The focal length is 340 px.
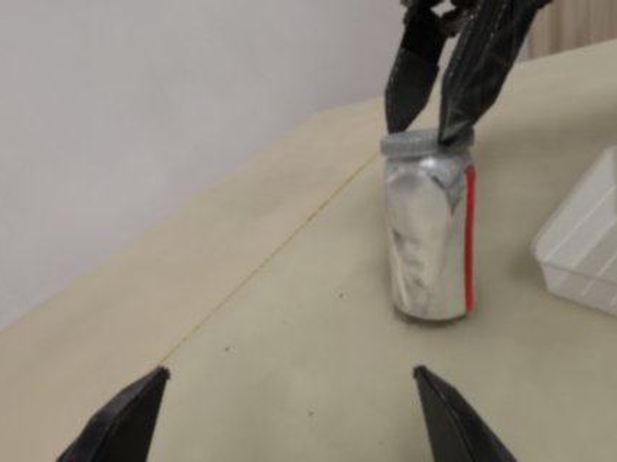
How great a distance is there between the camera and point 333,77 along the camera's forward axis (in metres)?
1.050

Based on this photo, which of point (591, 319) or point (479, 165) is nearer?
point (591, 319)

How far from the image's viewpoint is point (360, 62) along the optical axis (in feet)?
3.748

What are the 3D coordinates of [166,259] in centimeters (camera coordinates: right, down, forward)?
(-20.9, 4.2, 49.4)

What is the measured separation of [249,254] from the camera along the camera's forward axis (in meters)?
0.402

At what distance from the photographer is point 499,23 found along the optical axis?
0.142 metres

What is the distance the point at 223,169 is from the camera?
79.7 cm

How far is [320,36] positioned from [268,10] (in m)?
0.196

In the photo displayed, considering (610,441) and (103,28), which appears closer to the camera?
(610,441)

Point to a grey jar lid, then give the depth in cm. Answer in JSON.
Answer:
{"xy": [422, 137], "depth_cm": 17.1}

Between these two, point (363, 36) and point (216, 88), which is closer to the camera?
point (216, 88)

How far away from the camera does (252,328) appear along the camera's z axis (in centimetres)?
28.9

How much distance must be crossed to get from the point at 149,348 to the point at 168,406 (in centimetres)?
8.6

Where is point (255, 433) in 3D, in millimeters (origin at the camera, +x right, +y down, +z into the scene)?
(-33, 125, 206)

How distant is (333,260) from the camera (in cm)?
32.6

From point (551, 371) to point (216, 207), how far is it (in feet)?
1.764

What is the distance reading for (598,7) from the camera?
127.0 centimetres

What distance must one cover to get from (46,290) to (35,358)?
0.722 ft
